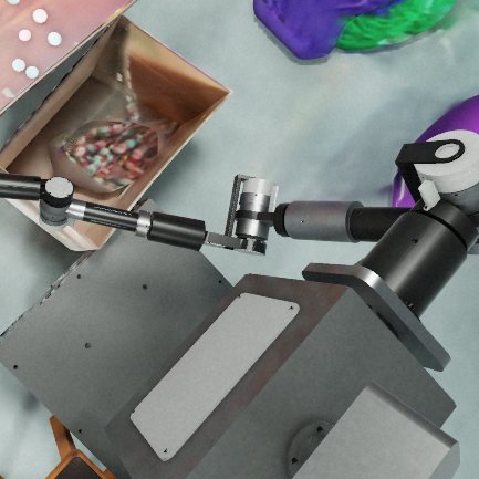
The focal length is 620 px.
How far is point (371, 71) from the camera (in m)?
2.10
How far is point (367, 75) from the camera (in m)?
2.09
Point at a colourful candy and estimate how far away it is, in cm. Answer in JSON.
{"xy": [128, 153], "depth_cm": 175.3}
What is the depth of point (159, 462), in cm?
64.4
